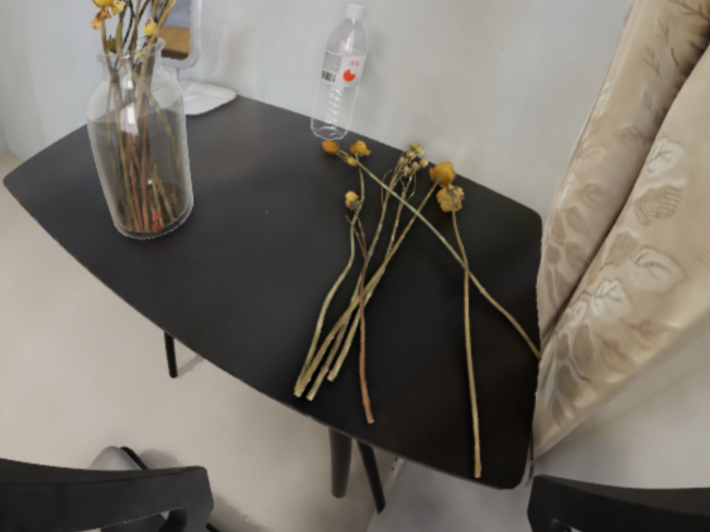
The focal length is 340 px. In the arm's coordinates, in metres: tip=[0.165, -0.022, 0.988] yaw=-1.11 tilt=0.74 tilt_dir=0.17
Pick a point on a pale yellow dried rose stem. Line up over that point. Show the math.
Pale yellow dried rose stem: pixel (450, 202)
Going straight down, the gripper lands at: (299, 516)
Offset right in the picture: about 0.130 m
Offset up in the picture: about 0.368 m
Picture right, in the arm's axes = (cos(yaw), sin(yaw)) = (cos(-1.11), sin(-1.11)) = (0.445, -0.896)
Picture up, in the arm's axes = (-sin(yaw), cos(yaw)) = (0.896, 0.445)
Move = offset right * picture right + offset up * picture up = 0.130 * (0.445, -0.896) + 0.368 * (0.896, 0.445) = (0.388, 0.047) m
Goal = tip + move = (0.165, -0.022) + (0.388, 0.047) = (0.553, 0.025) m
Length of the move = sqrt(0.388^2 + 0.047^2) = 0.391 m
Lined up before the move (within 0.02 m)? 0.391 >= 0.02, so no
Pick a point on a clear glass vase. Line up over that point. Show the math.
Clear glass vase: pixel (133, 133)
Going straight down, the gripper lands at: (299, 516)
Offset right in the picture: about -0.208 m
Offset up in the picture: about 0.226 m
Picture right, in the arm's axes = (cos(yaw), sin(yaw)) = (cos(-1.11), sin(-1.11)) = (0.445, -0.896)
Picture up, in the arm's axes = (-sin(yaw), cos(yaw)) = (0.896, 0.445)
Move = offset right * picture right + offset up * picture up = -0.208 * (0.445, -0.896) + 0.226 * (0.896, 0.445) = (0.110, 0.287) m
Goal = tip + move = (0.165, -0.022) + (0.110, 0.287) = (0.275, 0.265) m
Length of the move = sqrt(0.110^2 + 0.287^2) = 0.307 m
Lined up before the move (within 0.02 m)? 0.307 >= 0.02, so no
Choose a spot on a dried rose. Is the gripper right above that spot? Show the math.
Dried rose: pixel (354, 204)
Going straight down, the gripper lands at: (299, 516)
Offset right in the picture: about 0.002 m
Offset up in the picture: about 0.326 m
Picture right, in the arm's axes = (cos(yaw), sin(yaw)) = (cos(-1.11), sin(-1.11)) = (0.445, -0.896)
Picture up, in the arm's axes = (-sin(yaw), cos(yaw)) = (0.896, 0.445)
Move = offset right * picture right + offset up * picture up = 0.002 * (0.445, -0.896) + 0.326 * (0.896, 0.445) = (0.293, 0.143) m
Goal = tip + move = (0.165, -0.022) + (0.293, 0.143) = (0.458, 0.121) m
Length of the move = sqrt(0.293^2 + 0.143^2) = 0.326 m
Lined up (within 0.02 m)? 0.326 >= 0.02, so no
